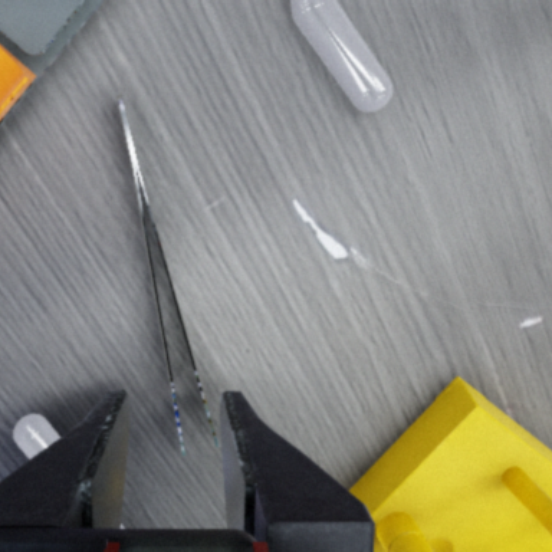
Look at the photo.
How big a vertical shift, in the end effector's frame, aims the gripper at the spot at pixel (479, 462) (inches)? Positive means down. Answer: +0.9
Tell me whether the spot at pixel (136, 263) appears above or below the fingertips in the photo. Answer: above
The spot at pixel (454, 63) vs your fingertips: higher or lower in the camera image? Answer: higher
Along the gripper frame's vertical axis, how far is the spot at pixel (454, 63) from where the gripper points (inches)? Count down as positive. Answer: -4.5
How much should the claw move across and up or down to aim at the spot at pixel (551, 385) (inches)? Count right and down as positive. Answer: (+5.6, -0.1)
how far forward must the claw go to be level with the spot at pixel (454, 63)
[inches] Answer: 0.4
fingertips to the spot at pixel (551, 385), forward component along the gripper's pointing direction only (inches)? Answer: 1.5
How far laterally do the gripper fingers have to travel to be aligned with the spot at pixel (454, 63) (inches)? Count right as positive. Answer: +3.4
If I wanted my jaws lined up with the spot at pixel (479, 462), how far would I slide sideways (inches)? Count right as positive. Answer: +4.3
